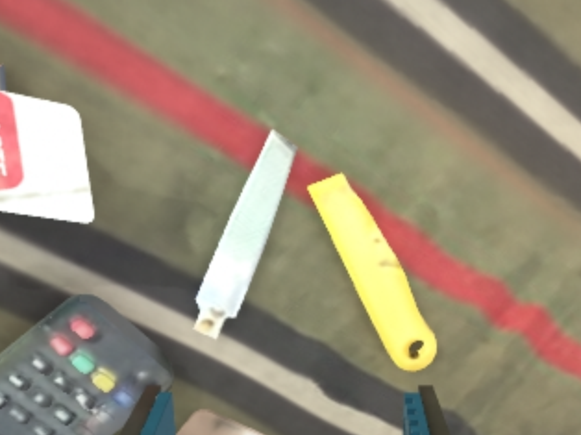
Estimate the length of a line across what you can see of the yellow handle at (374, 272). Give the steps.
Physical size ≈ 1.8 cm
Edges: (353, 283), (398, 261)
Apparent size = √((398 - 353)² + (283 - 261)²) = 50 px
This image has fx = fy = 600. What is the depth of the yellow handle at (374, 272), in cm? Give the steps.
Distance from the camera = focal length × physical size / apparent size = 600 × 1.8 / 50 = 21.6 cm
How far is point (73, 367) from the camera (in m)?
0.197
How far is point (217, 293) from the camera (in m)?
0.208
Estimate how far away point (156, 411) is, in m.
0.139
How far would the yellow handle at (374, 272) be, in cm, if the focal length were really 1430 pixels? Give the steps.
Distance from the camera = focal length × physical size / apparent size = 1430 × 1.8 / 50 = 51.5 cm
